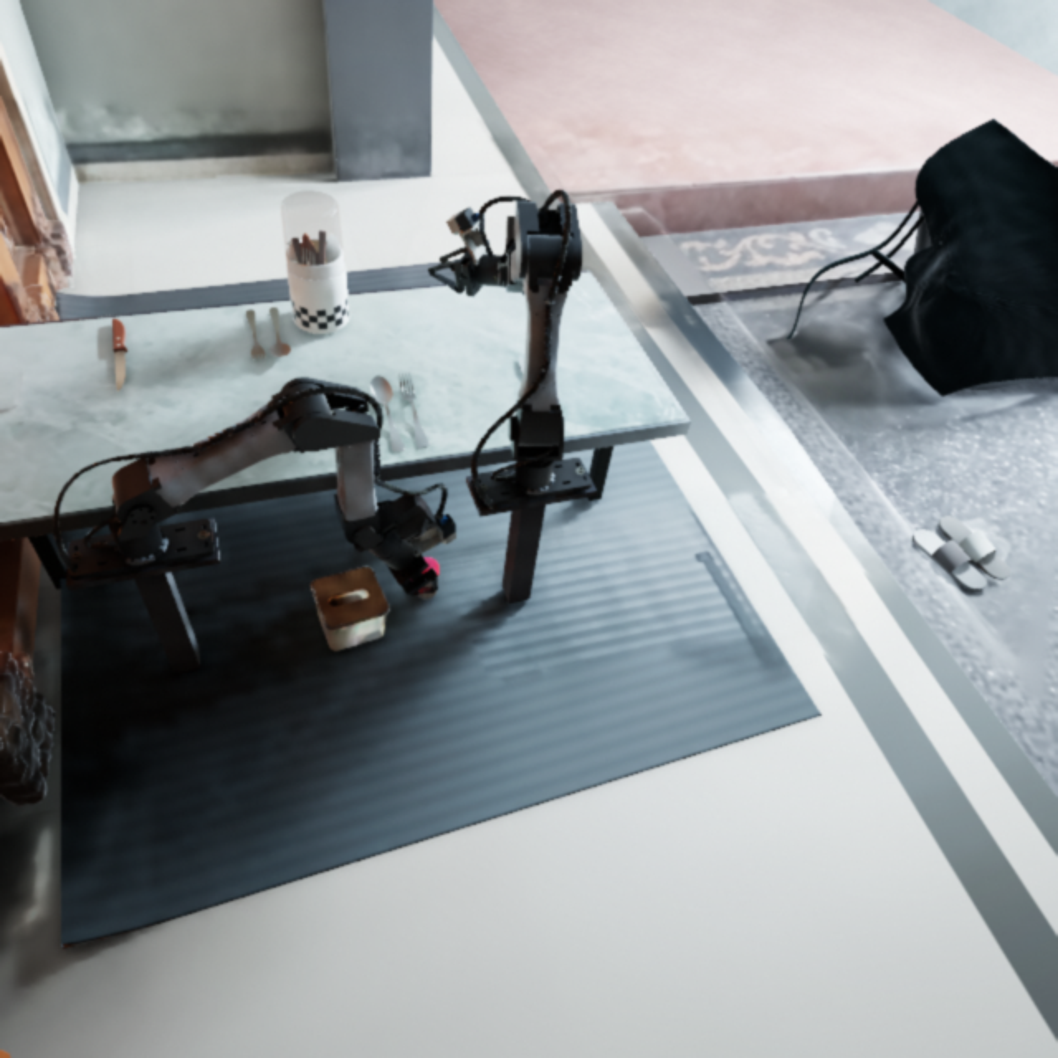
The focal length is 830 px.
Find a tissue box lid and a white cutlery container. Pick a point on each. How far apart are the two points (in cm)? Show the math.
Tissue box lid: at (329, 587), depth ≈ 152.0 cm
White cutlery container: at (311, 308), depth ≈ 159.0 cm
Offset across the image ≈ 53.4 cm
Depth offset = 159.0 - 152.0 = 7.0 cm
Distance = √(offset across the image² + depth offset²) = √(53.4² + 7.0²) = 53.9 cm
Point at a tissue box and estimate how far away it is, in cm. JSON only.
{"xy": [376, 625], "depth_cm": 152.2}
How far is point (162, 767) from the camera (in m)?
1.357
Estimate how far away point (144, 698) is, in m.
1.431
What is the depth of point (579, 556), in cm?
173.9
